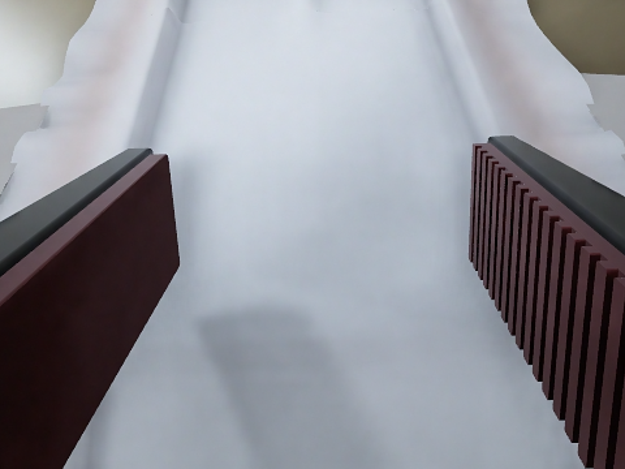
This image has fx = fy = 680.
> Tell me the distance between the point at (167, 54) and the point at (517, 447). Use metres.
About 0.115 metres apart.
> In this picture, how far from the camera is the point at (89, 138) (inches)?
It's 6.1 inches away.
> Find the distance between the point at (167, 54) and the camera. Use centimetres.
The point at (167, 54) sits about 16.2 centimetres away.
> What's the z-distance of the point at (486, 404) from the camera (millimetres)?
Around 124 millimetres.
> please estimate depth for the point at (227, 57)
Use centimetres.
The point at (227, 57) sits about 16.2 centimetres away.
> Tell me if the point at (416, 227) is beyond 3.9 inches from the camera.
Yes
